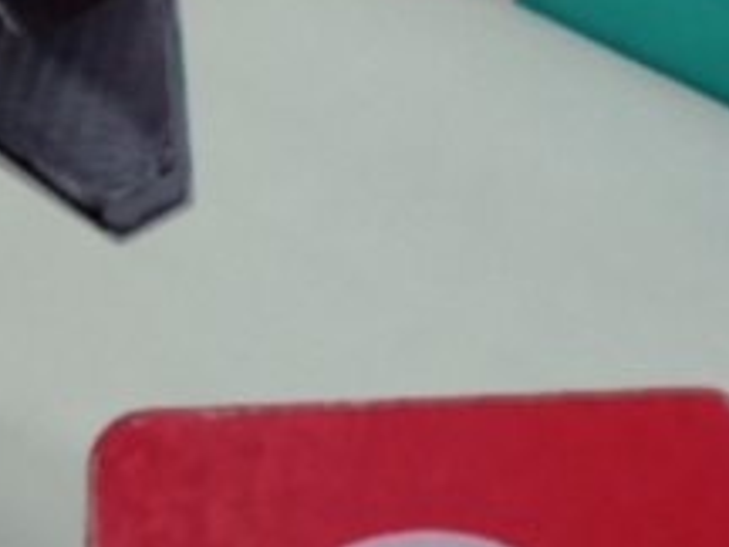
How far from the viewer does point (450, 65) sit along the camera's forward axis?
1.785 ft

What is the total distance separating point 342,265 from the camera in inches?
15.71

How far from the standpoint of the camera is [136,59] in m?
0.116

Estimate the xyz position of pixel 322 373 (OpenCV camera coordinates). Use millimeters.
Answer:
(-8, 19, 354)

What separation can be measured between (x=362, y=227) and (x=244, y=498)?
33.6cm

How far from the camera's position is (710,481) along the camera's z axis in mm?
84

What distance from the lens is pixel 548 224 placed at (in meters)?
0.457

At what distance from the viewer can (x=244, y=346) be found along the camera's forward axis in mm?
354

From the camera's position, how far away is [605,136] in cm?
53.1

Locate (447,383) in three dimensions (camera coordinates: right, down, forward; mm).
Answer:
(17, 22, 366)

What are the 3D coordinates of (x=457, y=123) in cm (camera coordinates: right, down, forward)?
(2.6, -4.2, 50.2)

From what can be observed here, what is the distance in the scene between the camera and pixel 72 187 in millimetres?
113

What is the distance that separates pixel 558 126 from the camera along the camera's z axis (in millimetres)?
526
